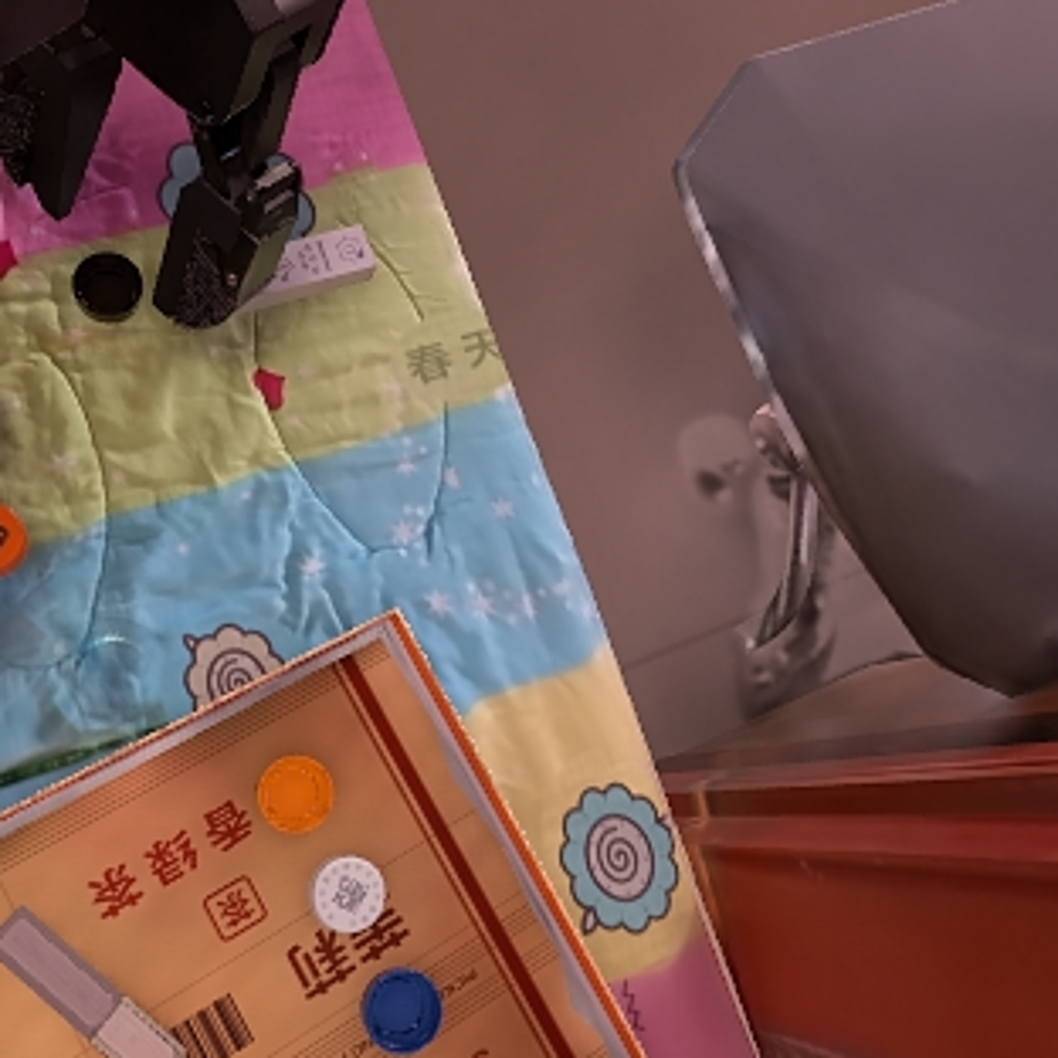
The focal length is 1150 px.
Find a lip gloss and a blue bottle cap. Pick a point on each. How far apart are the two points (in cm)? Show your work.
Lip gloss: pixel (72, 1002), depth ≈ 43.4 cm
Blue bottle cap: pixel (405, 1015), depth ≈ 47.2 cm
Difference across the image ≈ 12.7 cm
Depth difference = 47.2 − 43.4 = 3.8 cm
Distance = √(difference across the image² + depth difference²) = √(12.7² + 3.8²) = 13.3 cm
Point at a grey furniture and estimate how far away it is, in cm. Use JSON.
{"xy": [1012, 367], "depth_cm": 75.0}
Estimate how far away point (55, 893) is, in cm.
45.9
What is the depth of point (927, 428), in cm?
73.1
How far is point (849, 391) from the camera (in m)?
0.73
